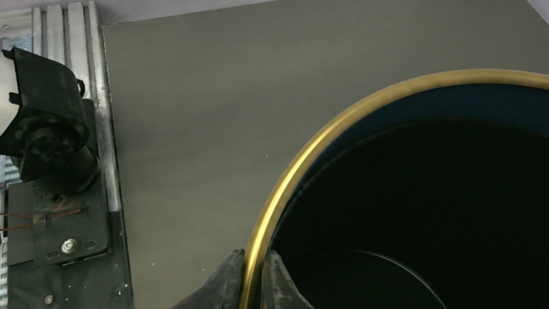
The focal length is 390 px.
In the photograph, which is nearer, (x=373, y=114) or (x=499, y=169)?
(x=373, y=114)

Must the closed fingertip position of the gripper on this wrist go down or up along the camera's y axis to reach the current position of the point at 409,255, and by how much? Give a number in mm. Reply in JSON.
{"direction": "down", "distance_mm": 73}

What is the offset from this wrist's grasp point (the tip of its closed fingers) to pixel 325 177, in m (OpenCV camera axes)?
(0.034, -0.018, 0.071)

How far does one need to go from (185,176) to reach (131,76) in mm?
176

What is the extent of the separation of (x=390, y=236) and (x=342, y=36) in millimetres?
347

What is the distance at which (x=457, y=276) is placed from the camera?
13.99 inches

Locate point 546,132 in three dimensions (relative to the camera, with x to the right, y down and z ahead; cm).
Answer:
(14.0, -1.1, 19.9)

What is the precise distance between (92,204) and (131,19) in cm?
36.7

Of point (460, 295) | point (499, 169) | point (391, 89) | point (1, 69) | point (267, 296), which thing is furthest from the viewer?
point (460, 295)

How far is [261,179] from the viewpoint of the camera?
46.8 centimetres

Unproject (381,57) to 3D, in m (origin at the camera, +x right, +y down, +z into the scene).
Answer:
(0.161, -0.146, 0.582)

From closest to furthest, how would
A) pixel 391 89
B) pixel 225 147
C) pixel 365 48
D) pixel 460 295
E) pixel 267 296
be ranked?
pixel 267 296, pixel 391 89, pixel 460 295, pixel 225 147, pixel 365 48

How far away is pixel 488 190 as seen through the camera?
0.254 meters

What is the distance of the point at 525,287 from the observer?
0.935 feet

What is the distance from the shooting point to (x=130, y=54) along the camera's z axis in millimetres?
551

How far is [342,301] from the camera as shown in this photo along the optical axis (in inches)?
15.35

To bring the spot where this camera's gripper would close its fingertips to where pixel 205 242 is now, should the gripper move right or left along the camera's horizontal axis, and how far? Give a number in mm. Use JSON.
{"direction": "left", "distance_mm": 69}

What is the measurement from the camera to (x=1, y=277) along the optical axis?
392 millimetres

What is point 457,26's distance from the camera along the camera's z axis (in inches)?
24.78

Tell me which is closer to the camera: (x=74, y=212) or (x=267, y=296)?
(x=267, y=296)

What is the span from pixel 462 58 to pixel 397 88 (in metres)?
0.509

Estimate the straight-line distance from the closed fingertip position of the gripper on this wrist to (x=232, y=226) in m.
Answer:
0.309

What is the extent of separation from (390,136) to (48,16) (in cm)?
58.1

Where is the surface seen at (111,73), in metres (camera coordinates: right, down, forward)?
(-0.224, -0.112, 0.532)

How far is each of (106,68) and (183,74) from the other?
114 millimetres

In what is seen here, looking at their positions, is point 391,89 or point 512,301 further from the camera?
point 512,301

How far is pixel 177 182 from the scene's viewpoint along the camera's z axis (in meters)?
0.458
